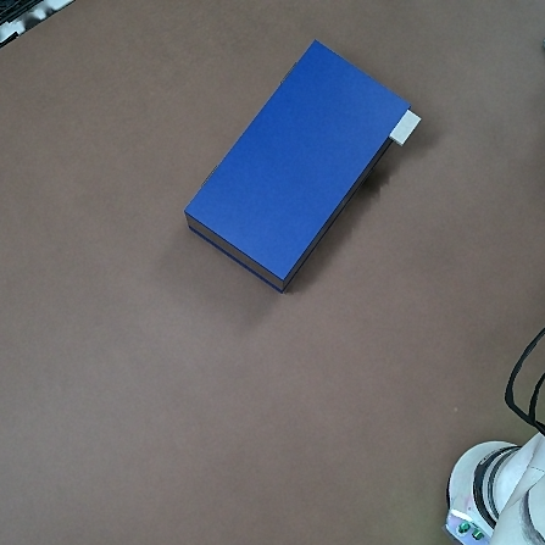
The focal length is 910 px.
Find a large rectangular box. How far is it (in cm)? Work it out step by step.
Position in the image: (278, 157)
Edge pixels: (230, 257), (369, 76)
Size in pixels = √((369 - 230)² + (257 - 76)²) = 228 px
True size ≈ 34.2 cm
Distance from the camera = focal length × true size / size in pixels = 910 × 34.2 / 228 = 136.5 cm
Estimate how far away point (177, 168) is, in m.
1.424
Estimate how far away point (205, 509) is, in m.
1.335
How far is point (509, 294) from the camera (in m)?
1.416
